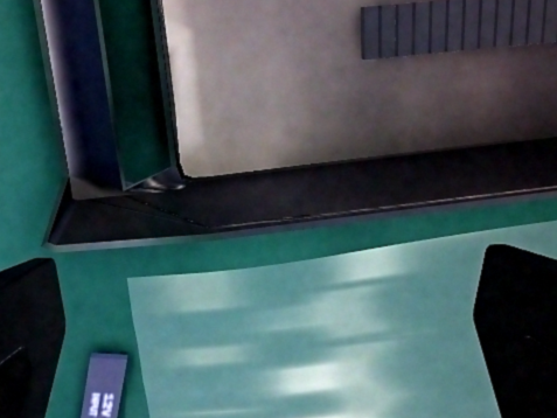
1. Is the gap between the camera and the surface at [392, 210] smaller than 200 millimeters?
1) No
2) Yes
2) Yes
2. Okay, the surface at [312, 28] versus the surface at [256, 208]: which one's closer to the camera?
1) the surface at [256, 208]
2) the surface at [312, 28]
1) the surface at [256, 208]
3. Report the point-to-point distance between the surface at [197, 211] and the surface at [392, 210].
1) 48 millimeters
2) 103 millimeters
1) 48 millimeters
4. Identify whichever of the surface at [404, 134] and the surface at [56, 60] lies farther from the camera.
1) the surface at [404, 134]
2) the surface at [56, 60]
1) the surface at [404, 134]
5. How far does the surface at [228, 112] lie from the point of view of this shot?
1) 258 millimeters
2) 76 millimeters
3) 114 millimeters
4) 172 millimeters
4) 172 millimeters
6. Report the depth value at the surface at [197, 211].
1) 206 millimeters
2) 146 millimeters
2) 146 millimeters
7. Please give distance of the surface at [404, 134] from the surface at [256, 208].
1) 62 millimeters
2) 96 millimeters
1) 62 millimeters
